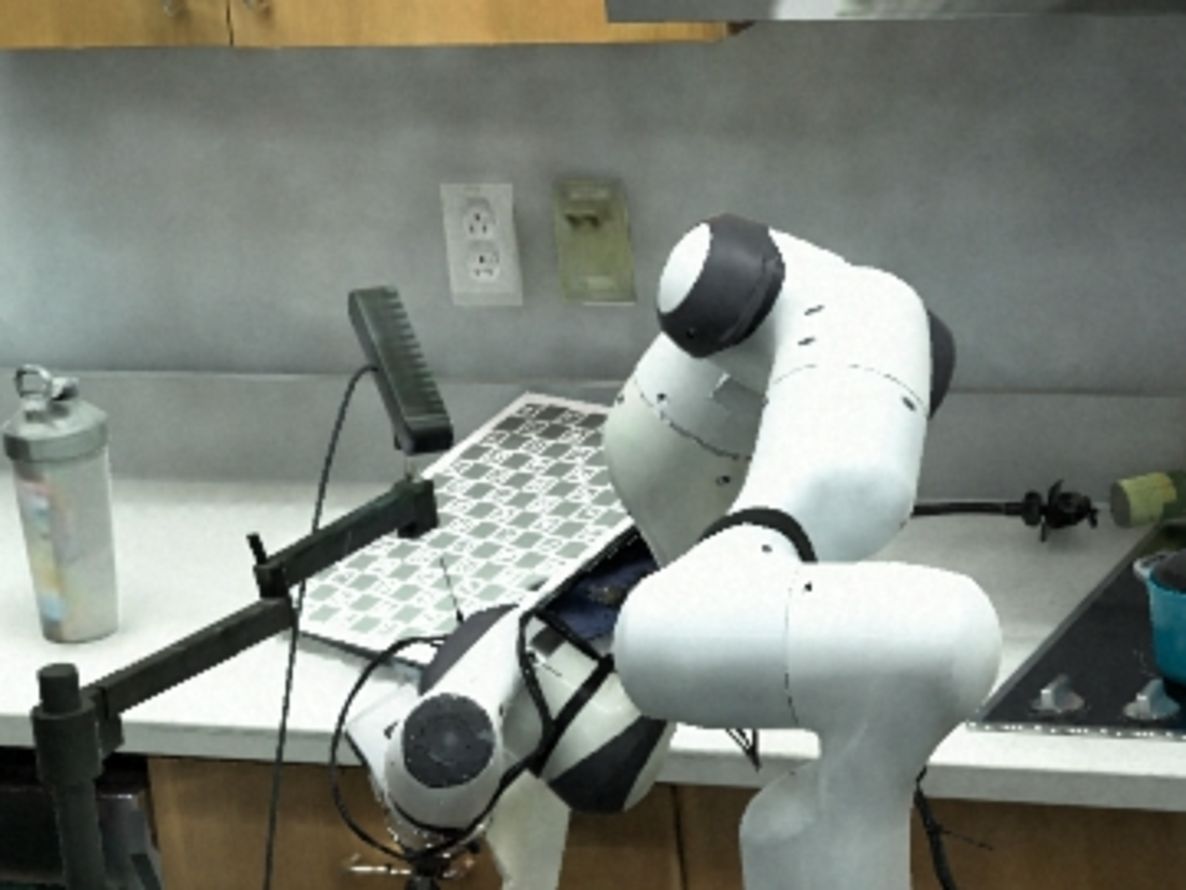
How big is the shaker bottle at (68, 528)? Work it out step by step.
Real size: about 24.0 cm
Edge pixels: (46, 371), (85, 643)
Size in the image = sqrt((85 - 46)^2 + (643 - 371)^2) = 275 px
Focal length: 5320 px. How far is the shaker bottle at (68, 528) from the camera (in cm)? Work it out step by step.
Distance from the camera = focal length * real size / size in the image = 5320 * 24.0 / 275 = 464.3 cm
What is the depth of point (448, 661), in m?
3.946
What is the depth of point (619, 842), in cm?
417.6
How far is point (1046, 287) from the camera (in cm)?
452.8
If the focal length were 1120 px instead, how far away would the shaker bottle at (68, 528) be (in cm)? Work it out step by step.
Distance from the camera = focal length * real size / size in the image = 1120 * 24.0 / 275 = 97.7 cm
